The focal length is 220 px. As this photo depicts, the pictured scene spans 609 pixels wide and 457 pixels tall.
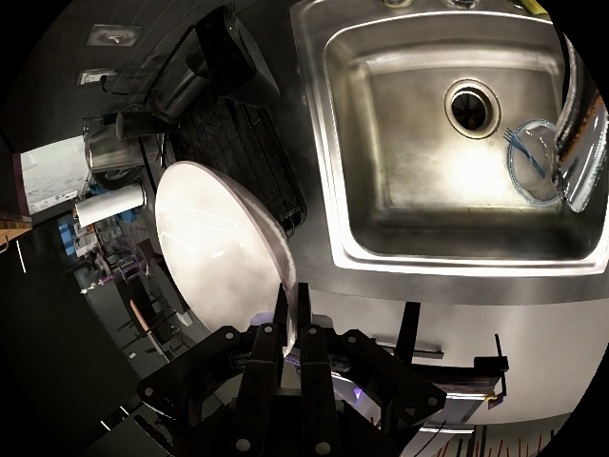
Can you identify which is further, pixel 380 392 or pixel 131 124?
pixel 131 124

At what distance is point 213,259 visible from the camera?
23.3 centimetres

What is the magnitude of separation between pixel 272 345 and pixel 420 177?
0.411 m

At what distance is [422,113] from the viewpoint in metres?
0.343

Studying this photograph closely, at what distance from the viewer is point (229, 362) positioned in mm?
94

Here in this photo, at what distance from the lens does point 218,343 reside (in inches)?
3.48

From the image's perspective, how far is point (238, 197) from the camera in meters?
0.110

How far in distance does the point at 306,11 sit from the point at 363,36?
0.338 feet

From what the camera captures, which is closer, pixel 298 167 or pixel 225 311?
pixel 225 311

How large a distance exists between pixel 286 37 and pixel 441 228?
0.448 m

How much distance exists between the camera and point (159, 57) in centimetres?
36.0

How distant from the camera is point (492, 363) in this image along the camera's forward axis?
1.179ft

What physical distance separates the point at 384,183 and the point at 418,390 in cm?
41.2

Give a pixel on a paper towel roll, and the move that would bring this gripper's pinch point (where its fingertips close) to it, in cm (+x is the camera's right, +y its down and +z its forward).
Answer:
(111, 205), offset (-69.9, -12.9, 45.9)

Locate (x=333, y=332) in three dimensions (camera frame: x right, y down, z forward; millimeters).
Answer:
(15, 53, 104)

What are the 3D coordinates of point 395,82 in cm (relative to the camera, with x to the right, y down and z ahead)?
(17.4, -28.0, 34.2)

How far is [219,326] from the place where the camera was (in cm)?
21.2
